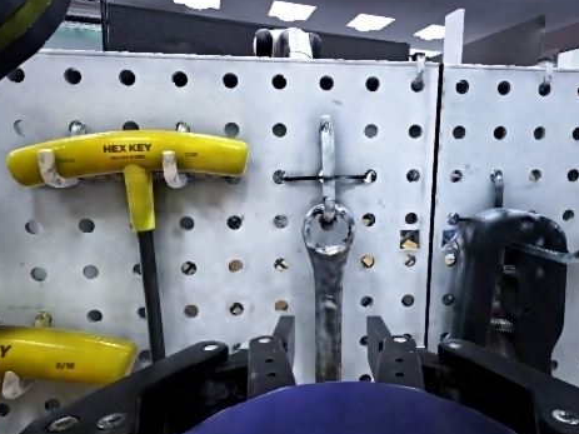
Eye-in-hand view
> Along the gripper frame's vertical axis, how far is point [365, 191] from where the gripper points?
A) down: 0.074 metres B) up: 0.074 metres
B) up: 0.074 metres
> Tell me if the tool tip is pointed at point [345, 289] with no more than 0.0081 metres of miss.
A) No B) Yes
A) No
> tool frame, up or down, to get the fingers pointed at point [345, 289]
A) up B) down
A) up
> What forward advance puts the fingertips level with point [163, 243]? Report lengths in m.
0.007 metres.
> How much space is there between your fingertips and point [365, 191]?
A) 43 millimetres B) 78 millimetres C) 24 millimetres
B) 78 millimetres
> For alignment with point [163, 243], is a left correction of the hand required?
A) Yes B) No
A) Yes
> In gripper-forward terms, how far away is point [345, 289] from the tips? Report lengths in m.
0.025 metres.
